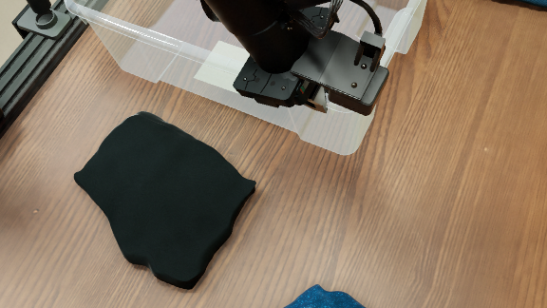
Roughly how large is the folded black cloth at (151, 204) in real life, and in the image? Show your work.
True span ≈ 16.0 cm
Edges: (120, 249), (197, 139)
Apparent span = √((197 - 120)² + (249 - 139)²) = 134 px
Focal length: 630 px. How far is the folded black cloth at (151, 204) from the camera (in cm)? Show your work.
Distance = focal length · true span / apparent span = 630 · 16.0 / 134 = 75.2 cm
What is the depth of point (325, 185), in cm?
76.6
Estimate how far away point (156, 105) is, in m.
0.850
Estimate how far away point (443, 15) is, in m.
0.890
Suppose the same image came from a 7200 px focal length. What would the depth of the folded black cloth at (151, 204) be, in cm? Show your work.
Distance = focal length · true span / apparent span = 7200 · 16.0 / 134 = 859.7 cm
